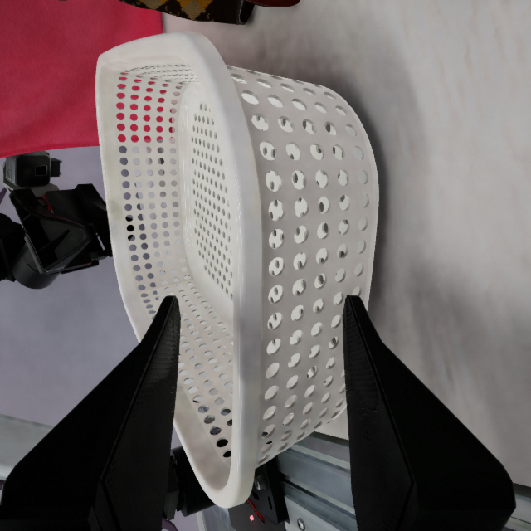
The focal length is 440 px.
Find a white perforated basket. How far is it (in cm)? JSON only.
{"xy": [250, 383], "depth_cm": 16.9}
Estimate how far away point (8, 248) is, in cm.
57.4
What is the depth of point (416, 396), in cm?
11.4
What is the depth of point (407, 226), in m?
0.198
